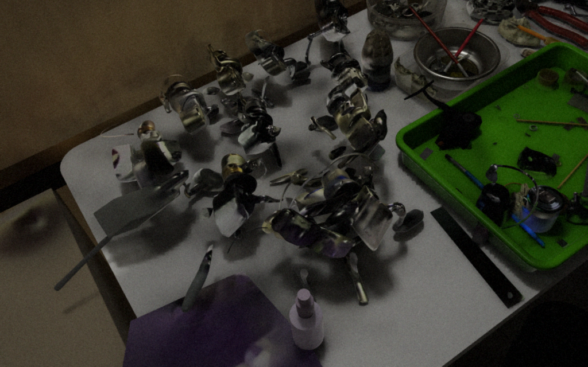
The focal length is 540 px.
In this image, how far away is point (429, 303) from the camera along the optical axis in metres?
0.679

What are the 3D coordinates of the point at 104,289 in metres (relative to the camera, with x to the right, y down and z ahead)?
(-0.299, 0.168, 0.849)

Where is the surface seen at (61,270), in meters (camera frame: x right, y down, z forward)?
(-0.351, 0.132, 0.813)

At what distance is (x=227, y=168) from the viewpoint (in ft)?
2.361

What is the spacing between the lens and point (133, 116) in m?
0.944

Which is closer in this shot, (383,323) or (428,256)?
(383,323)

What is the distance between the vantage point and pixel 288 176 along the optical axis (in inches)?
32.08

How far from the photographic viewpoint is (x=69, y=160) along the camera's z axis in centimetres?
88.4

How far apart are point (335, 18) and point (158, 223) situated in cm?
44.5

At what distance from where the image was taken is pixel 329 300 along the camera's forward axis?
69.3cm

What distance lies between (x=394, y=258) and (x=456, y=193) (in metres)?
0.122

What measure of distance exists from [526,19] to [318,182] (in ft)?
1.799

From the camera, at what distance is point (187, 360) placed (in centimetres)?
65.6

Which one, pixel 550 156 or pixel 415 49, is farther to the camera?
pixel 415 49

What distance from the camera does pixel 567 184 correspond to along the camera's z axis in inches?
30.14

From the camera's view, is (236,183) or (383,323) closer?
(383,323)

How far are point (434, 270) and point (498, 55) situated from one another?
402 millimetres

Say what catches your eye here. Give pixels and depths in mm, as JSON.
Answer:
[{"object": "shiny metallic fitting", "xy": [332, 238], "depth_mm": 630}]
